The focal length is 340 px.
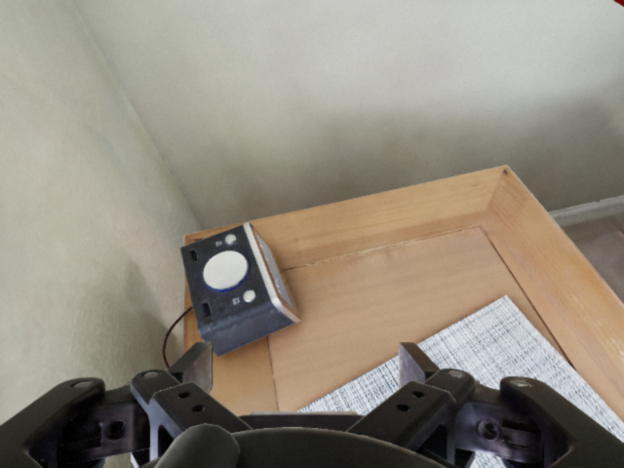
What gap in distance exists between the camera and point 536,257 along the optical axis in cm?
35.7

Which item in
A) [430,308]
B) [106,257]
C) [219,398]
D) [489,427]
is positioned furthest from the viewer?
[106,257]

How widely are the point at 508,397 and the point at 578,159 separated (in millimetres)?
1032

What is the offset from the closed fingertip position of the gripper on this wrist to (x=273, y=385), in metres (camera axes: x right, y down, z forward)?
(-0.031, 0.076, 0.135)

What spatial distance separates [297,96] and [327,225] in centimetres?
28.8

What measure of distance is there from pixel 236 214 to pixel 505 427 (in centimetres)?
72.5

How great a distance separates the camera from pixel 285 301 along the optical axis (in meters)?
0.303

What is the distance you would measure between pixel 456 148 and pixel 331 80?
13.89 inches

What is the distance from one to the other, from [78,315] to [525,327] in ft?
1.332

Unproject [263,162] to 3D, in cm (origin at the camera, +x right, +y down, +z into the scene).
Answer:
(-9.6, -14.2, 67.8)

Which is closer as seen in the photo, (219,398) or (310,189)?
(219,398)

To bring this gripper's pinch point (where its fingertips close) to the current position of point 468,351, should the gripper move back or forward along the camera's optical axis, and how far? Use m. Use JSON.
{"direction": "forward", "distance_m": 0.137}

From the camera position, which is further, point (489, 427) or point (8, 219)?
point (8, 219)

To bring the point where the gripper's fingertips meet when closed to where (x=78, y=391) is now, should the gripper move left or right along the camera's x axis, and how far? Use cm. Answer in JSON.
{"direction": "left", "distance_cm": 6.5}

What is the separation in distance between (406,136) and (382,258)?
1.364 ft

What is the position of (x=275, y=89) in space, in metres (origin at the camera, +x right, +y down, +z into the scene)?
(-0.060, -0.239, 0.563)

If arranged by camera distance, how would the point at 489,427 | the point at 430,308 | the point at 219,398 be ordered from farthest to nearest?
1. the point at 430,308
2. the point at 219,398
3. the point at 489,427

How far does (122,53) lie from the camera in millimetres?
475

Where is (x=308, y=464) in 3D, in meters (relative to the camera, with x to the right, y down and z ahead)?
(0.000, 0.022, 0.033)

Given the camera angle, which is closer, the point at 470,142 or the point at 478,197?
the point at 478,197

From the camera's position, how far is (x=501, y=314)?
0.322 metres

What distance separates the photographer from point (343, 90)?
590 millimetres

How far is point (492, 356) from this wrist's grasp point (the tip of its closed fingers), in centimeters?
21.6

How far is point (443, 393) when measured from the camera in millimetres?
90

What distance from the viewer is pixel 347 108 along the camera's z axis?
0.620 m

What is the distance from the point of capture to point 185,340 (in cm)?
33.8

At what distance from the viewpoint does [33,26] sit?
0.332 meters
